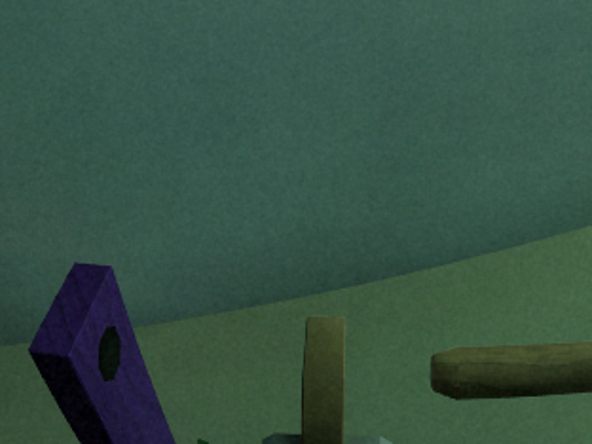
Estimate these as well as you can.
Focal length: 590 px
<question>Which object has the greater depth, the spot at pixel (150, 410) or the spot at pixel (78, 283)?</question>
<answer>spot at pixel (150, 410)</answer>
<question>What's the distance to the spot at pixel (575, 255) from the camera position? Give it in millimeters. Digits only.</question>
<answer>350</answer>
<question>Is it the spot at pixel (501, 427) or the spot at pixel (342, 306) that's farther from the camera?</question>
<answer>spot at pixel (342, 306)</answer>
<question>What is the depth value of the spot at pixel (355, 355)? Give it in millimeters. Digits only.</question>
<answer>303</answer>
